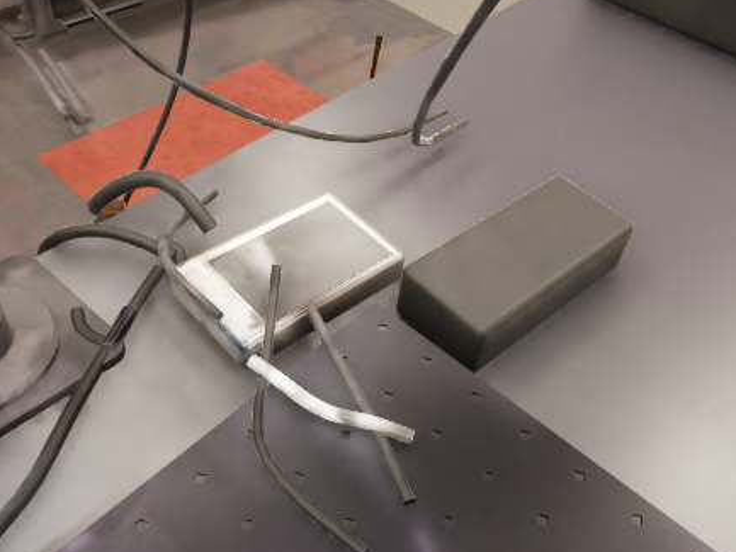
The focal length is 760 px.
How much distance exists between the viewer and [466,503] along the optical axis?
0.280 metres

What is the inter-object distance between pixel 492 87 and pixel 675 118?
4.80 inches

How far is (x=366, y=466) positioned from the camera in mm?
287

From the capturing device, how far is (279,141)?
0.443 meters

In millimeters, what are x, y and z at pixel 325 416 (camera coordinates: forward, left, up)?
(296, 16, -55)

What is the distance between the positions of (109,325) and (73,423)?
0.053m

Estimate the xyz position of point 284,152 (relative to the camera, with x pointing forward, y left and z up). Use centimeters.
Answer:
(43.7, 4.8, 7.1)

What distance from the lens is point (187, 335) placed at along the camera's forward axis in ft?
1.118

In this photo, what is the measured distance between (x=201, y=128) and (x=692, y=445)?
1.483 m

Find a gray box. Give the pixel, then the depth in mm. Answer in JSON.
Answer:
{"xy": [539, 277], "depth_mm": 340}

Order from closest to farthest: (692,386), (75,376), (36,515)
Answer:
(36,515)
(75,376)
(692,386)

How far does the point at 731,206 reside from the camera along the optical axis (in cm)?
44.0

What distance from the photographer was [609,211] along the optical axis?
0.376 m

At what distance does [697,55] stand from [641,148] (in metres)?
0.142

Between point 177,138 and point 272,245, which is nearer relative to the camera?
point 272,245

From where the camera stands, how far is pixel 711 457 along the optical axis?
32.1cm

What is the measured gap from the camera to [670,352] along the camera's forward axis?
0.359m

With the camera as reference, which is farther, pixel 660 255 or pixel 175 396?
pixel 660 255
